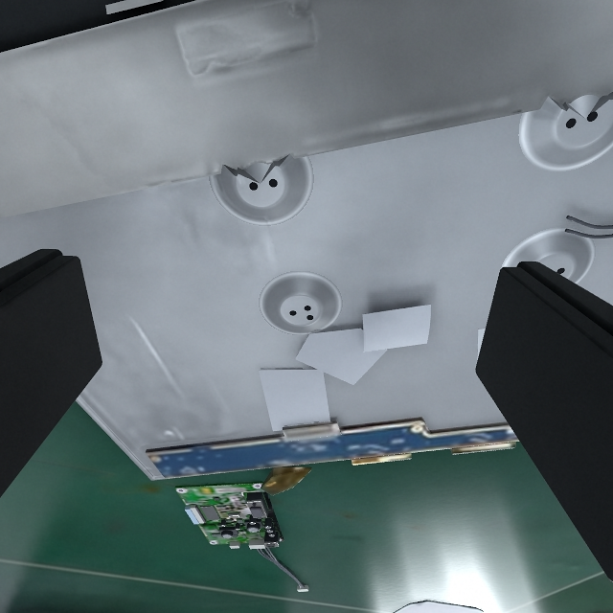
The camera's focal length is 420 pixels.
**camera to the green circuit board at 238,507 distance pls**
Approx. 35.5 centimeters

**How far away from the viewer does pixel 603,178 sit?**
Approx. 16.0 centimeters

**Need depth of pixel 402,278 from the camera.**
Approx. 19.1 centimeters

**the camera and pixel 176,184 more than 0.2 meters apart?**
Nope

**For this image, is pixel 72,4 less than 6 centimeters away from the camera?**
Nope

